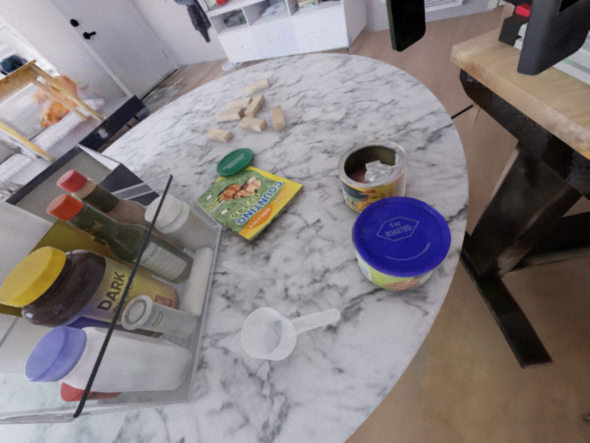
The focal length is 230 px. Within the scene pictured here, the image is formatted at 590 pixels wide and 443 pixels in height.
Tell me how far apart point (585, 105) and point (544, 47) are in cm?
43.5

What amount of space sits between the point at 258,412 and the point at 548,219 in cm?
66.2

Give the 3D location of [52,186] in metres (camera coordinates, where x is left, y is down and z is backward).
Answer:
(0.561, -0.081, -0.531)

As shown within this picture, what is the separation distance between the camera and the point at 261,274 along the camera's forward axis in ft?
1.064

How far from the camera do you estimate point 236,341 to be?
28.4 cm

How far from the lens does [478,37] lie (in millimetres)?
519

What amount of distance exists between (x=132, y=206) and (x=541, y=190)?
72.9 centimetres

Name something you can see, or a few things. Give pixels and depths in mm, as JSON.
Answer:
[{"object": "blue lid", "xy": [408, 238], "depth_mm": 222}, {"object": "counting book", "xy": [258, 192], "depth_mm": 408}, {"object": "green sauce bottle", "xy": [132, 234], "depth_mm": 278}, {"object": "measuring cup", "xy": [276, 344], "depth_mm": 266}]

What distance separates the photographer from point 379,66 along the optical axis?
0.528m

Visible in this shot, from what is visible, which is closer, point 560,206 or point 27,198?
point 560,206

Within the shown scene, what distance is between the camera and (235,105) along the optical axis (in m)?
0.627

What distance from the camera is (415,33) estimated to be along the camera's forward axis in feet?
0.509

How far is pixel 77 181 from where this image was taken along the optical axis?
266 millimetres

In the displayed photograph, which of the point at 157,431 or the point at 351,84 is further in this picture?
the point at 351,84

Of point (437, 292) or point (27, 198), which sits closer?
point (437, 292)

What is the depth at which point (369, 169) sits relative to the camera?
0.303 meters

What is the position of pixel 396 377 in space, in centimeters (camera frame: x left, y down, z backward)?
(-9.6, 14.7, -21.7)

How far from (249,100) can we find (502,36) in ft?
1.863
